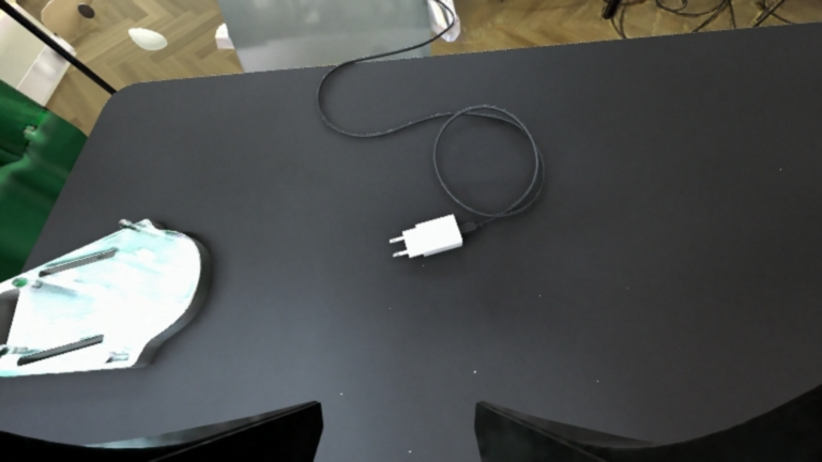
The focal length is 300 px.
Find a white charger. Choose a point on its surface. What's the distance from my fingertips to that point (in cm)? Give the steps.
Where the fingertips would meet: pixel (398, 412), depth ≈ 10.3 cm
White charger: pixel (429, 244), depth ≈ 35.2 cm
Forward = object depth - fingertip depth = 35.2 - 10.3 = 24.9 cm
Right of the fingertips ≈ 2.6 cm
Down from the fingertips ≈ -4.7 cm
Total distance = √(forward² + right² + down²) = √(24.9² + 2.6² + (-4.7)²) = 25.5 cm
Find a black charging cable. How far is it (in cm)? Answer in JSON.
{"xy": [463, 229], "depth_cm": 36.8}
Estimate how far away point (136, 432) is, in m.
0.325
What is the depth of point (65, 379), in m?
0.354
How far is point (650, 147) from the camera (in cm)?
40.0
